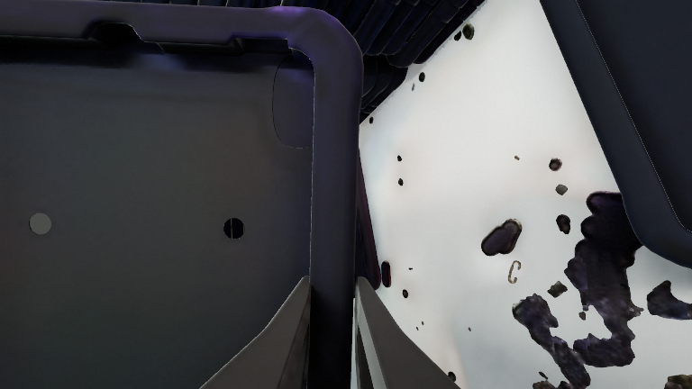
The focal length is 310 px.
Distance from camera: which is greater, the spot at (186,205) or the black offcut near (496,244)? The black offcut near (496,244).
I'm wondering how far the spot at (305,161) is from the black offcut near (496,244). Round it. ~20 cm.
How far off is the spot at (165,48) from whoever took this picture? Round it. ~10 cm.
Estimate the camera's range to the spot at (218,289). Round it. ~11 cm.
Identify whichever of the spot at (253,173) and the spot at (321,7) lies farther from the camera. The spot at (321,7).
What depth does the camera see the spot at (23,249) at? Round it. ~11 cm.
